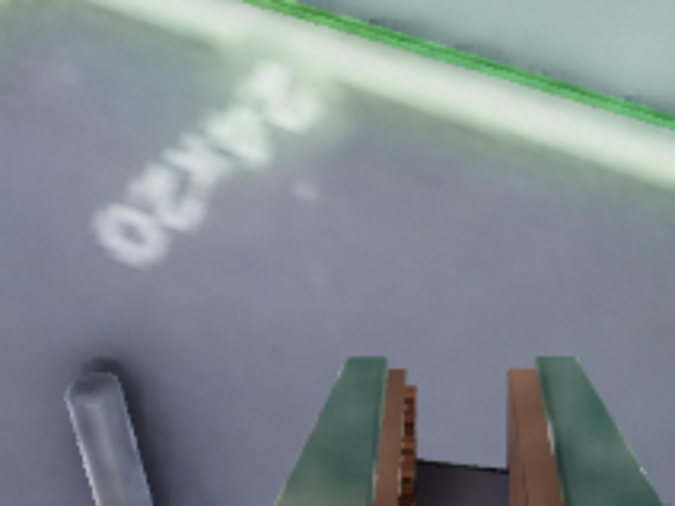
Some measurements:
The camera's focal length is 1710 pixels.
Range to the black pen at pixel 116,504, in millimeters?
280 millimeters, roughly.
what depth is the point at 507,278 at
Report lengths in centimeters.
It's roughly 27.1 centimeters from the lens.
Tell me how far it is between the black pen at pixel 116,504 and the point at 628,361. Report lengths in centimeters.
About 8.6 centimeters.
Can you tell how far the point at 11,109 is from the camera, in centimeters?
It's roughly 26.1 centimeters from the lens.
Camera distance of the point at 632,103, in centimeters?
Looks like 25.8 centimeters.
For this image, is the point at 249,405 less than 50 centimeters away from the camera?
Yes.
